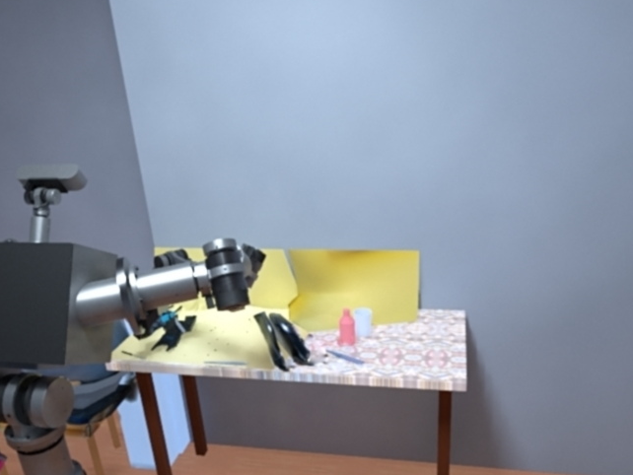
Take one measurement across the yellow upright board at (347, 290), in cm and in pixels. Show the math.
True size: about 44.1 cm
Endpoints: (296, 290), (418, 290)
Size in the image = 418 - 296 = 122 px
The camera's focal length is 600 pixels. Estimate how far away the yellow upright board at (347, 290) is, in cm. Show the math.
Distance from the camera = focal length * true size / size in the image = 600 * 44.1 / 122 = 216.9 cm
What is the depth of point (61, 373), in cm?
212.2
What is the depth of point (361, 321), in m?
1.984
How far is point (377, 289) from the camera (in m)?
2.164
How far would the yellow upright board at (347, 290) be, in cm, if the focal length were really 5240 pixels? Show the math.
Distance from the camera = focal length * true size / size in the image = 5240 * 44.1 / 122 = 1894.1 cm
